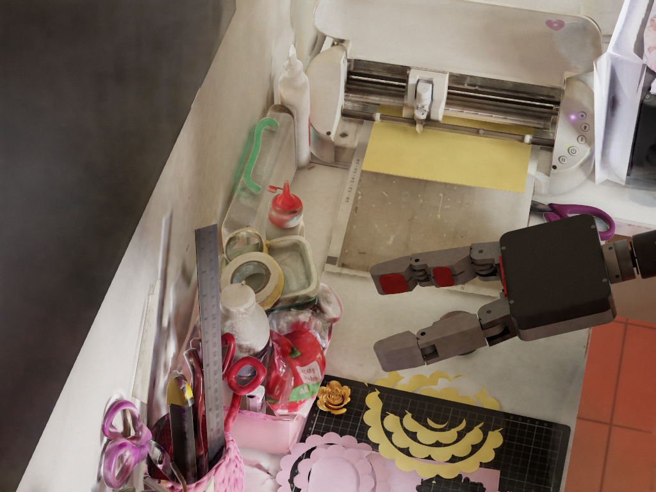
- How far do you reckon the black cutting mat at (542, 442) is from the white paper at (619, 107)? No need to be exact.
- 0.5 m
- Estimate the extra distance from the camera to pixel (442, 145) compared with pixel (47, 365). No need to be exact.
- 0.8 m
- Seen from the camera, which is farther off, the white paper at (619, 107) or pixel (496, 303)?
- the white paper at (619, 107)
